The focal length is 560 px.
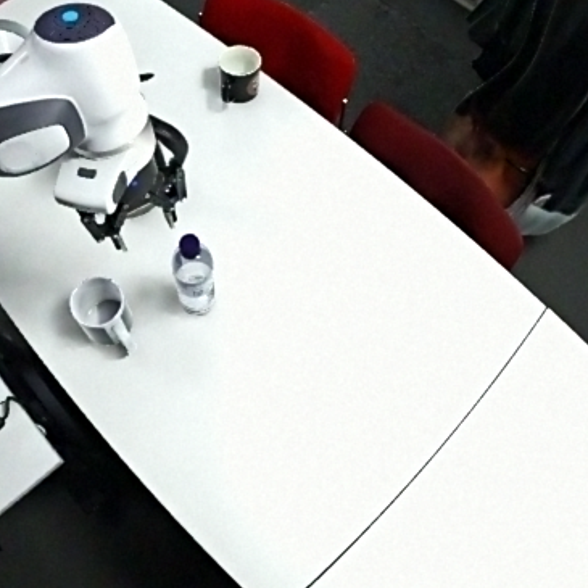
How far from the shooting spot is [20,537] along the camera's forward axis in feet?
4.631

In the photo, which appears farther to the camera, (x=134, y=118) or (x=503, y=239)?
(x=503, y=239)

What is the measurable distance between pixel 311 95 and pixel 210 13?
347mm

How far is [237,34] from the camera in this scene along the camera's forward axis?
4.485 feet

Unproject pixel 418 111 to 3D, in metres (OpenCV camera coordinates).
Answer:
(0.507, -0.716, 2.140)

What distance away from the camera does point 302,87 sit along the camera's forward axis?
1.395m

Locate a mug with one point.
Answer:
(97, 298)

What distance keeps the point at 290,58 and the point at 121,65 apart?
1015 mm

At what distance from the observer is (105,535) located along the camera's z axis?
1.452 meters

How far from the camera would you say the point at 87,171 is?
0.510 m

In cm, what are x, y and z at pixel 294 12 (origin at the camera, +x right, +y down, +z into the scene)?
(1.2, -68.5, 125.8)

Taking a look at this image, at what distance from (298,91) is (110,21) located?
41.52 inches

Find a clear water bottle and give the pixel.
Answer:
[190,297]

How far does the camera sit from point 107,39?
41.1 cm

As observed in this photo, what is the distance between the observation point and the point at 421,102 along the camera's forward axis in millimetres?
2163

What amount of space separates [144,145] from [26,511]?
1360mm

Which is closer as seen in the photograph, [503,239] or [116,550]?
[503,239]

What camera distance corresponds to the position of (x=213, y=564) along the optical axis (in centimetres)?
145.9
